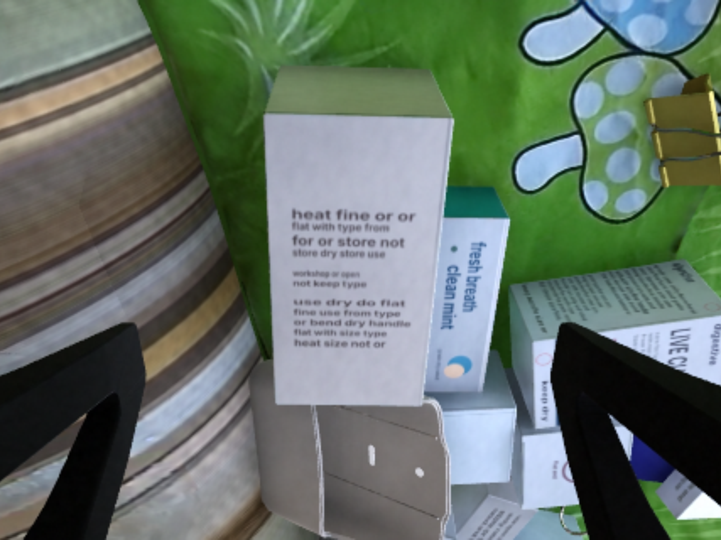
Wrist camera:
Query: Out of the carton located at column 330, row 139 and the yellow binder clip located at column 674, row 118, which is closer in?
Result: Pretty sure it's the carton.
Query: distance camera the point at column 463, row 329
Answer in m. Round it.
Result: I'd estimate 0.23 m.
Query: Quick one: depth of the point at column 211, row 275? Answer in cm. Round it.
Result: Roughly 23 cm from the viewpoint.
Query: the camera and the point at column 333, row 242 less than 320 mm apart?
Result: yes
